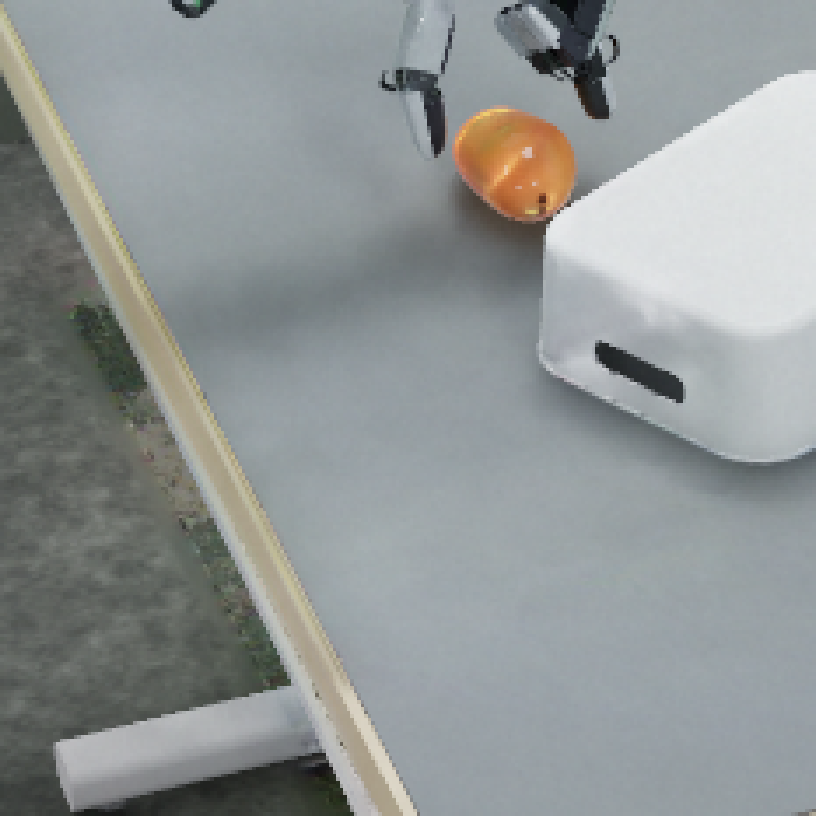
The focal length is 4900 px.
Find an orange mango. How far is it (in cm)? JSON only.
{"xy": [527, 148], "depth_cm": 304.4}
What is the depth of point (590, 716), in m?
2.654
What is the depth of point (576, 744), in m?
2.635
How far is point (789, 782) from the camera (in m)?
2.592
